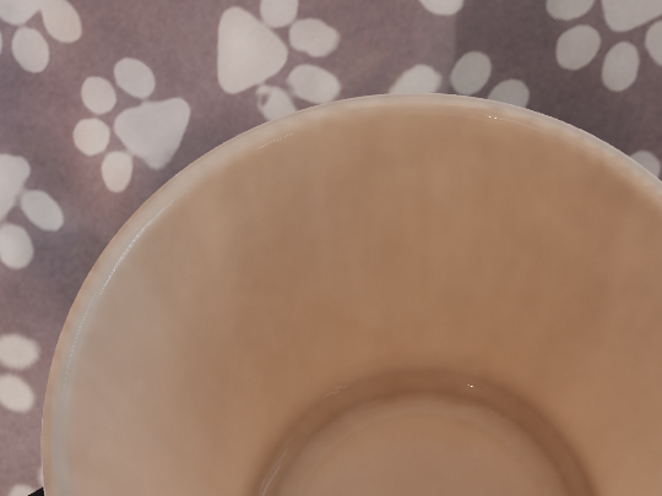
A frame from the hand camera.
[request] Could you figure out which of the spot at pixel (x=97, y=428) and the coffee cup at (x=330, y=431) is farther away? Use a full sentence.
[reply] Between the spot at pixel (x=97, y=428) and the coffee cup at (x=330, y=431), the one lying at greater depth is the coffee cup at (x=330, y=431).
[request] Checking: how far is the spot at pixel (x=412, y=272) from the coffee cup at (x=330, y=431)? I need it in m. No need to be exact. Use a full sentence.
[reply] A string stretched from the spot at pixel (x=412, y=272) to the coffee cup at (x=330, y=431) would measure 0.04 meters.
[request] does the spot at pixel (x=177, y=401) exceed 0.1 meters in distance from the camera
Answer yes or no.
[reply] Yes.
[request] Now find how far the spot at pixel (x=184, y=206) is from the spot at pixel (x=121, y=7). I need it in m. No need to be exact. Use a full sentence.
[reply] Between the spot at pixel (x=121, y=7) and the spot at pixel (x=184, y=206), the distance is 0.13 meters.
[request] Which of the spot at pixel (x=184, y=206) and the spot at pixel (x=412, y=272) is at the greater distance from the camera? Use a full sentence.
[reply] Of the pair the spot at pixel (x=184, y=206) and the spot at pixel (x=412, y=272), the one farther out is the spot at pixel (x=412, y=272).
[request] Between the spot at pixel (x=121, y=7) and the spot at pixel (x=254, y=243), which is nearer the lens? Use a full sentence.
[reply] Looking at the spot at pixel (x=254, y=243) and the spot at pixel (x=121, y=7), what sits nearer the lens is the spot at pixel (x=254, y=243).
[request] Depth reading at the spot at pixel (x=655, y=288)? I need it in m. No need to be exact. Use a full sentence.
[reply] The range from the camera to the spot at pixel (x=655, y=288) is 0.12 meters.
